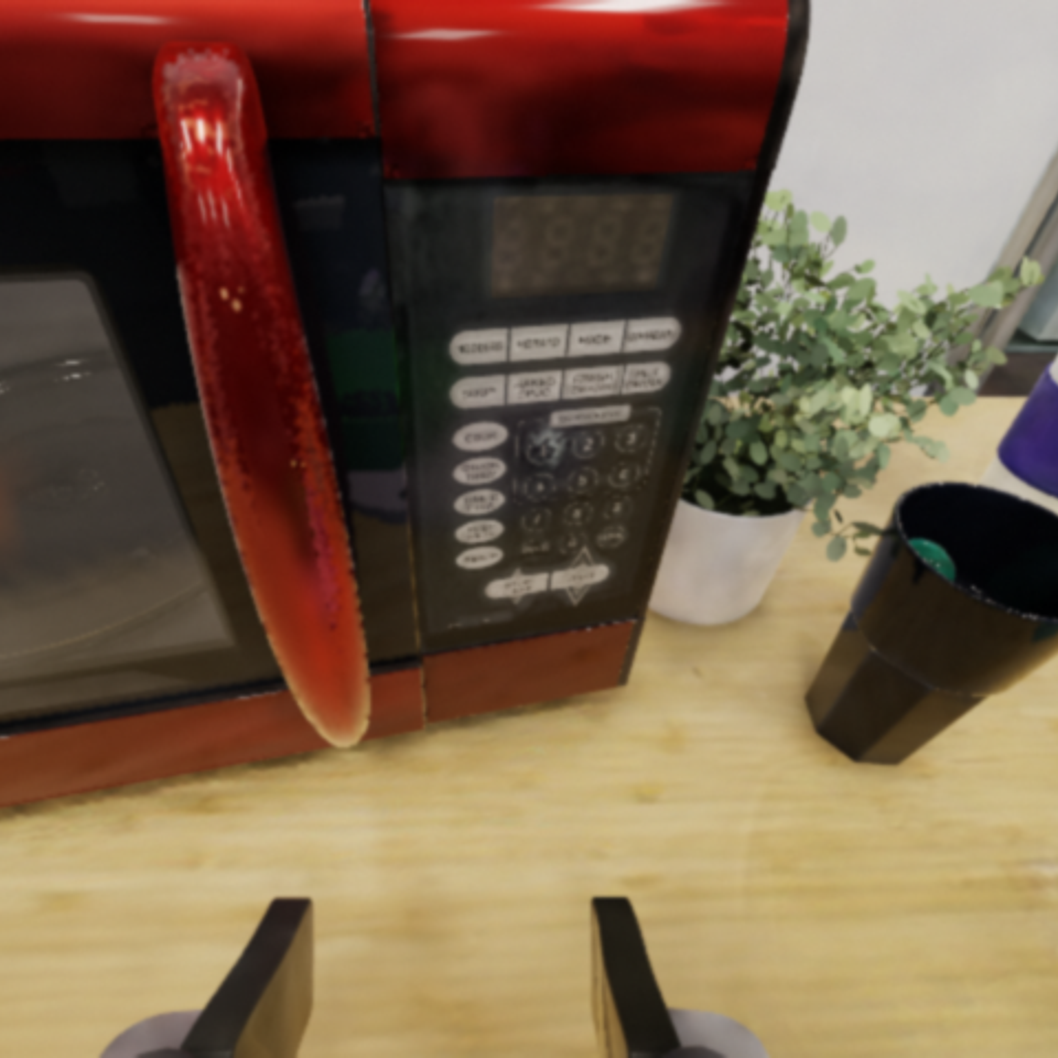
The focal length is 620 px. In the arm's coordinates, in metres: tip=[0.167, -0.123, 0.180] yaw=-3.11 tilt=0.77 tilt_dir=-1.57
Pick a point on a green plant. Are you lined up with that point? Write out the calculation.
Green plant: at (737, 560)
Going straight down, the gripper lands at: (459, 1056)
Error right in the image: about 0.140 m
Error up in the image: about 0.196 m
Image right, in the arm's axes = (cos(yaw), sin(yaw)) = (cos(-3.11), sin(-3.11)) = (-1.000, -0.032)
Image up, in the arm's axes = (-sin(yaw), cos(yaw)) = (0.032, -1.000)
Move = error right * image right + error up * image up = 0.140 * (-1.000, -0.032) + 0.196 * (0.032, -1.000) = (-0.134, -0.200) m
New position = tip + move = (0.167, -0.123) + (-0.134, -0.200) = (0.033, -0.323) m
Distance to move = sqrt((-0.134)^2 + (-0.200)^2) = 0.241 m
Lined up (within 0.02 m)? 0.241 >= 0.02, so no
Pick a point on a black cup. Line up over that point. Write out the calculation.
Black cup: at (1028, 558)
Going straight down, the gripper lands at: (459, 1056)
Error right in the image: about 0.237 m
Error up in the image: about 0.152 m
Image right, in the arm's axes = (cos(yaw), sin(yaw)) = (cos(-3.11), sin(-3.11)) = (-1.000, -0.032)
Image up, in the arm's axes = (-sin(yaw), cos(yaw)) = (0.032, -1.000)
Move = error right * image right + error up * image up = 0.237 * (-1.000, -0.032) + 0.152 * (0.032, -1.000) = (-0.232, -0.160) m
New position = tip + move = (0.167, -0.123) + (-0.232, -0.160) = (-0.065, -0.283) m
Distance to move = sqrt((-0.232)^2 + (-0.160)^2) = 0.282 m
Lined up before moving (within 0.02 m)? 0.282 >= 0.02, so no
